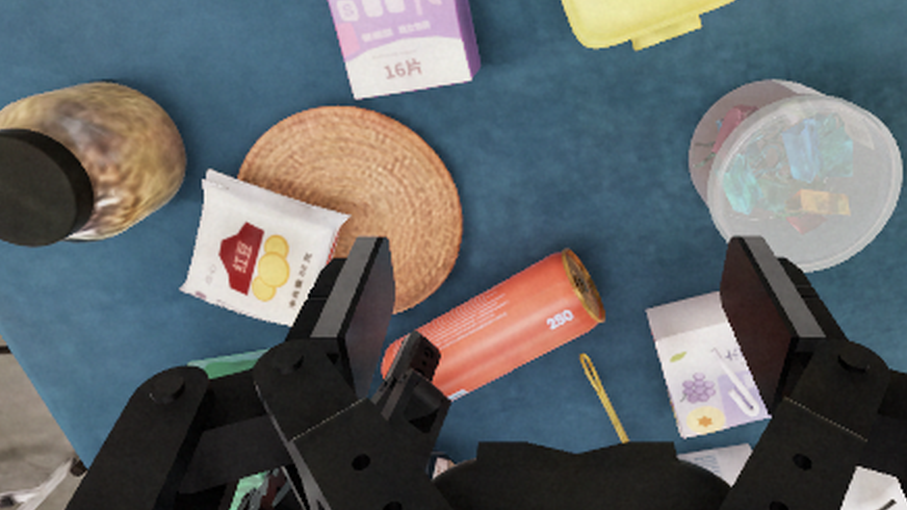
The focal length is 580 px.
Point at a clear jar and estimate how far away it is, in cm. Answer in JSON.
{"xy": [111, 128], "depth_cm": 32.9}
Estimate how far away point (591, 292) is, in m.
0.398
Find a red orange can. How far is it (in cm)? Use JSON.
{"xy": [494, 327], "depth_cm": 37.0}
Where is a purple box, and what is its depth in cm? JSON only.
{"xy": [408, 46], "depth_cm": 31.6}
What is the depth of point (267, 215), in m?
0.359
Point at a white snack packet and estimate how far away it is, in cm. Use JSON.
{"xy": [248, 275], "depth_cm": 37.3}
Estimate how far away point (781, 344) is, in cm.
11.5
